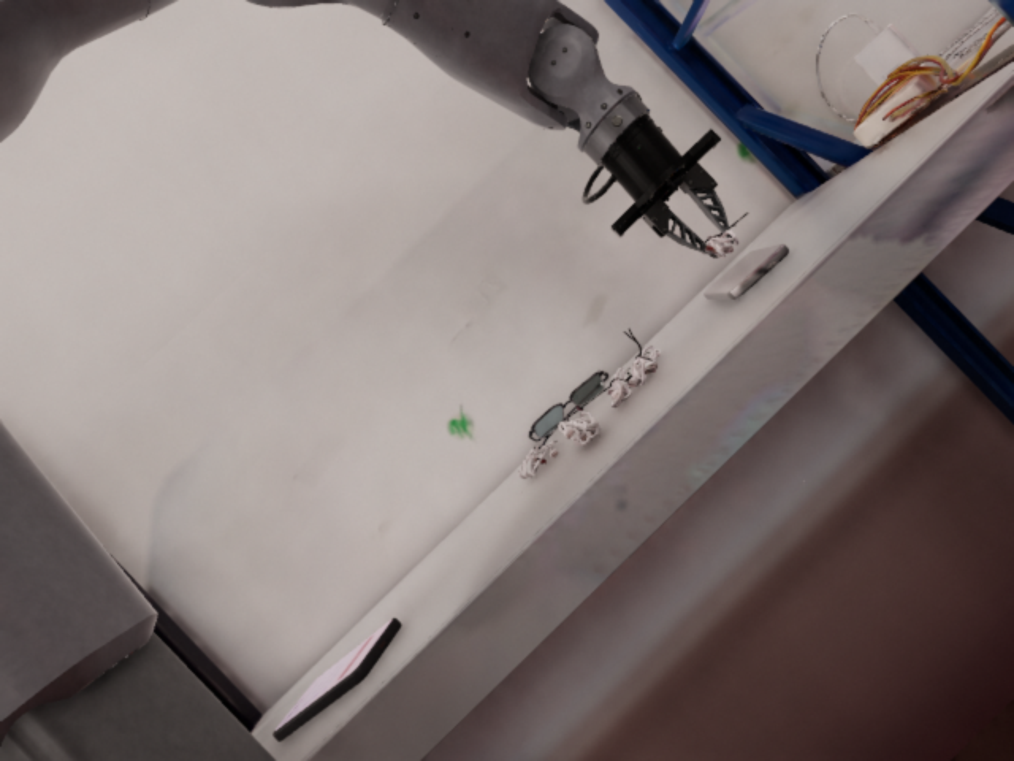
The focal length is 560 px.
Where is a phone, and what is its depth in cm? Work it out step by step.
Pixel: (769, 259)
Opposite edges: (716, 299), (778, 244)
Size in the image = sqrt((778 - 716)**2 + (299 - 244)**2) = 83 px
Real size ~ 8.6 cm
Distance from the camera = focal length * real size / size in the image = 560 * 8.6 / 83 = 58.0 cm
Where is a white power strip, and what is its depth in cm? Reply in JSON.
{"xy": [894, 111], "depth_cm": 57.1}
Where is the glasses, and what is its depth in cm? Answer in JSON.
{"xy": [545, 428], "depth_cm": 75.7}
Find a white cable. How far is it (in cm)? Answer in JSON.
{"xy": [583, 441], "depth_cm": 54.0}
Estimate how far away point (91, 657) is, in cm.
28.2
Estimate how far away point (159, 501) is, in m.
0.803
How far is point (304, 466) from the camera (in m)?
0.809
